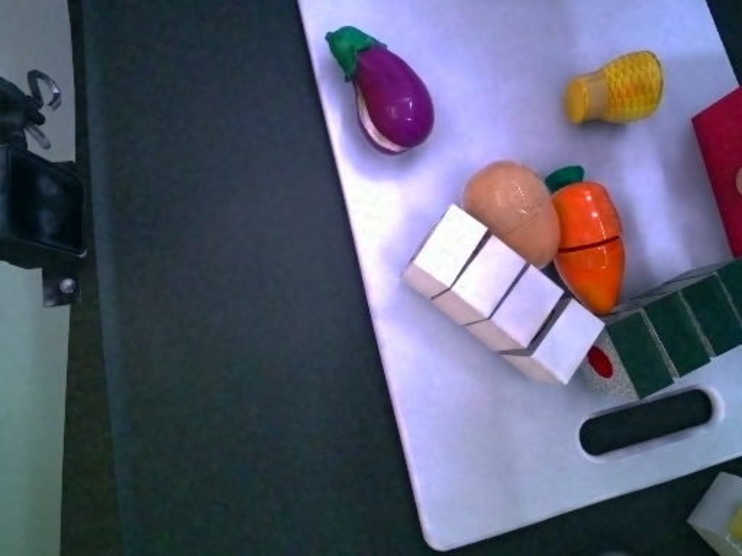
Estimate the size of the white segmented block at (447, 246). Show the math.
Physical span ≈ 4.9 cm
Edges: (418, 291), (469, 214)
Span in the image = √((469 − 418)² + (291 − 214)²) = 92 px
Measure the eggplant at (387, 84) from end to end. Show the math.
Physical span ≈ 7.2 cm
Edges: (353, 26), (421, 143)
Span in the image = √((421 − 353)² + (143 − 26)²) = 135 px
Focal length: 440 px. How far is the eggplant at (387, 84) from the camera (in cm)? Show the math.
Distance = focal length × physical span / span in the image = 440 × 7.2 / 135 = 23.5 cm
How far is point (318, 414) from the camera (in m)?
0.229
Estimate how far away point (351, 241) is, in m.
0.248
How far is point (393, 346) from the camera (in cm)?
23.2
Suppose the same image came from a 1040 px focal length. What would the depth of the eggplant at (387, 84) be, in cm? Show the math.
Distance = focal length × physical span / span in the image = 1040 × 7.2 / 135 = 55.5 cm
